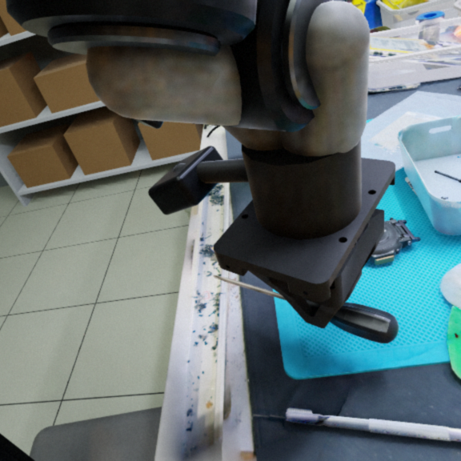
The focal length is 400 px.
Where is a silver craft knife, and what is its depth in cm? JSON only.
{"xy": [423, 430], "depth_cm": 23.1}
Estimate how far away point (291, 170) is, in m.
0.179
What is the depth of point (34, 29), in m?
0.104
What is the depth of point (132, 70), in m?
0.100
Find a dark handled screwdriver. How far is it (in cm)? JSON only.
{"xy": [373, 328], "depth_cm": 24.9}
